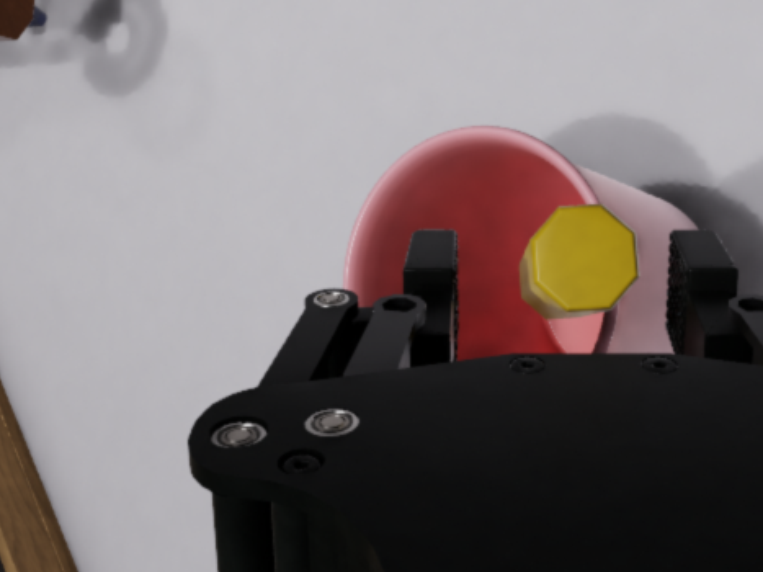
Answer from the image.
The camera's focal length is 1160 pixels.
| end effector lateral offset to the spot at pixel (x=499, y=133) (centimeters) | 1 to the left |
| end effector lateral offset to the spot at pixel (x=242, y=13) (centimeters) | 10 to the left |
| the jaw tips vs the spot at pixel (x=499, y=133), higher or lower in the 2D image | lower |
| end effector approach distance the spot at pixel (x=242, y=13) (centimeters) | 22 |
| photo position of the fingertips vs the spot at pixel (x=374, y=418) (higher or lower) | higher |
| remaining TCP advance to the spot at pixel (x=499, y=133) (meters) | 0.06 |
